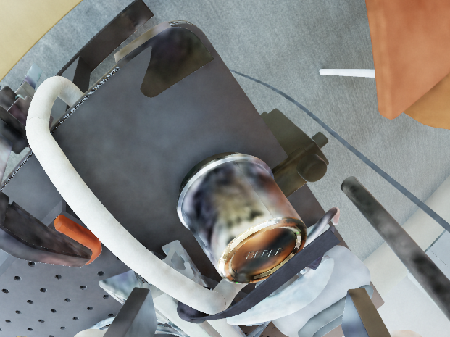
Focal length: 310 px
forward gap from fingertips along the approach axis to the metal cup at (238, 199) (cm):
5.9
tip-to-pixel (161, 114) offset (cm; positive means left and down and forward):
5.5, -7.3, 7.4
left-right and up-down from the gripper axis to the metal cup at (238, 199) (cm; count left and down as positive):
0.7, -2.5
